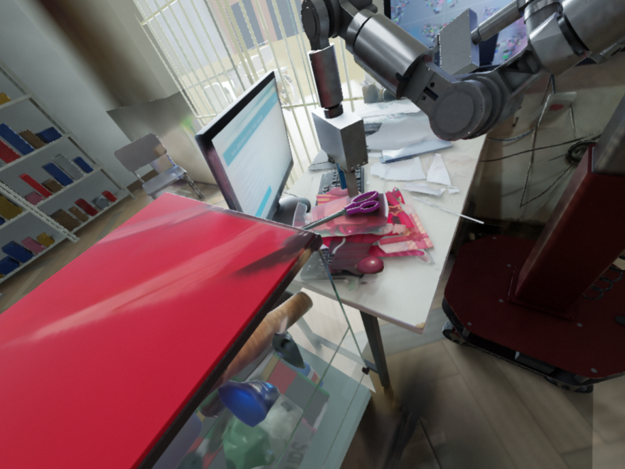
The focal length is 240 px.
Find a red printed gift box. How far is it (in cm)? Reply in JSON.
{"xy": [379, 217], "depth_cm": 60.7}
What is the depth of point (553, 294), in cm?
77.9
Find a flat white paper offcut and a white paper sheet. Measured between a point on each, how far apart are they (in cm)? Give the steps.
Flat white paper offcut: pixel (407, 168), depth ≈ 75.0 cm
White paper sheet: pixel (407, 133), depth ≈ 85.0 cm
Offset across the image ≈ 16.1 cm
Depth offset = 85.0 - 75.0 = 10.0 cm
Straight-line distance = sqrt(offset across the image^2 + depth offset^2) = sqrt(16.1^2 + 10.0^2) = 19.0 cm
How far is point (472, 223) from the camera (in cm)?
137.4
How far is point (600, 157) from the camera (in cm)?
50.6
